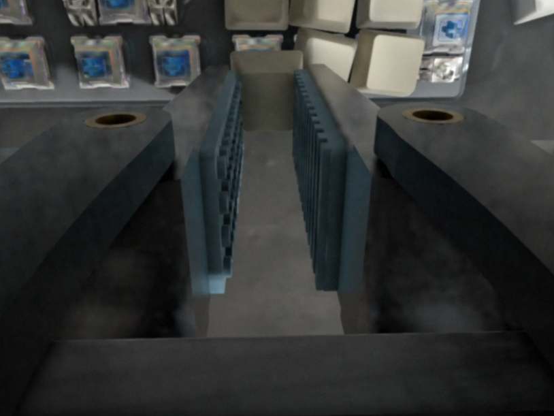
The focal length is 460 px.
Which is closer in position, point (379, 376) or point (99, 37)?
point (379, 376)

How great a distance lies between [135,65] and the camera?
0.145 meters

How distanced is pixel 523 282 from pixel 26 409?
0.084 feet

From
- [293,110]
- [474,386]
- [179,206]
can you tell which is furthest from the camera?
[293,110]

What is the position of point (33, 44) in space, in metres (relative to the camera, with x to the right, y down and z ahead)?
(-0.075, -0.050, 0.138)

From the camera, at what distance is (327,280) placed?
0.065 metres

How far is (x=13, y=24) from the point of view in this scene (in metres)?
0.138

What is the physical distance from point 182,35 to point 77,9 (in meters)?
0.031

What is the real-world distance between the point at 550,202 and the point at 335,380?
0.057 feet

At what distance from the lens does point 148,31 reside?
0.463 feet

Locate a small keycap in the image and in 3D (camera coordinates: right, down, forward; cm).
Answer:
(268, 83), at (-0.2, -3.0, 10.8)

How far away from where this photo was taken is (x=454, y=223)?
1.24 inches

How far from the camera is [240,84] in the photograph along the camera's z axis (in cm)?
10.5

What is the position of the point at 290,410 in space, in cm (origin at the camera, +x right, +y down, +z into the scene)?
(0.1, 0.9, 2.1)

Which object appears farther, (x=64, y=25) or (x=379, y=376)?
(x=64, y=25)

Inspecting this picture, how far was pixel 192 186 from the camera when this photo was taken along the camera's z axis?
0.051 m

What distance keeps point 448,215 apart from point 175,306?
1.19 inches

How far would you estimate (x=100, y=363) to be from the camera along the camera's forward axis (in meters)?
0.023
